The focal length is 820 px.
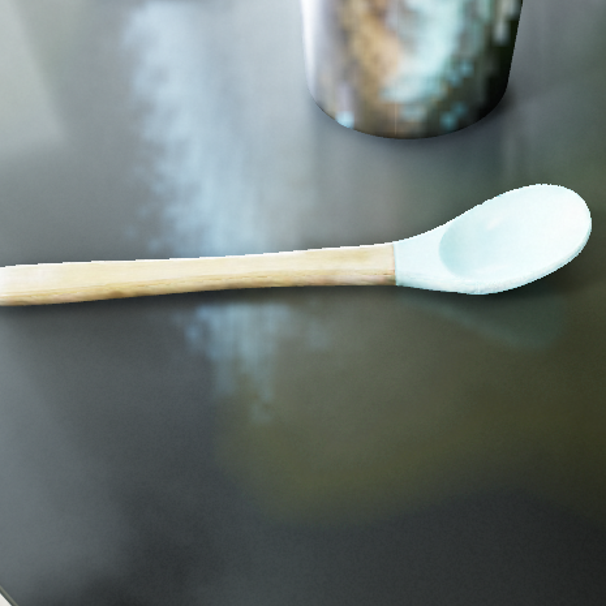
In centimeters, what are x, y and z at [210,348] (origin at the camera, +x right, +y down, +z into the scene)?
(-4.5, 2.2, 40.4)

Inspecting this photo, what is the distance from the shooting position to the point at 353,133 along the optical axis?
495 millimetres

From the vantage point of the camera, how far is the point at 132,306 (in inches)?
16.65

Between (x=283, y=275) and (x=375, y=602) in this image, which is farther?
(x=283, y=275)

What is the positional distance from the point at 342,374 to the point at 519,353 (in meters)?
0.09

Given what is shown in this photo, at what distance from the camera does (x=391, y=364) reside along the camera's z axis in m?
0.39

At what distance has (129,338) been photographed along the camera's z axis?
1.348 ft

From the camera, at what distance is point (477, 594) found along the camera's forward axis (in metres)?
0.32

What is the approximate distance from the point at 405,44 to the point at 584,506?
0.25m

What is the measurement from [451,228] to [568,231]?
2.40 inches

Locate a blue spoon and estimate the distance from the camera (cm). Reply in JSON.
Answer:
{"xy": [520, 239], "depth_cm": 41.2}

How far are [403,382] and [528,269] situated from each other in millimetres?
82

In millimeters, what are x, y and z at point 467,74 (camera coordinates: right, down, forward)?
(93, -129, 455)

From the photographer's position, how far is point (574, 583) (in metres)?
0.32

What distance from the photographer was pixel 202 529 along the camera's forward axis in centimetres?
34.7

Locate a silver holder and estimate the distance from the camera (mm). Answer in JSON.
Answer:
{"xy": [438, 16], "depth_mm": 417}

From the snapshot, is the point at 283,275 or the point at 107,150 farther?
the point at 107,150

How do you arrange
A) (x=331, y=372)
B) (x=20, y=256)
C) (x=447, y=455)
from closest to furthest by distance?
(x=447, y=455), (x=331, y=372), (x=20, y=256)

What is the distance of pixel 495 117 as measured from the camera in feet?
1.63
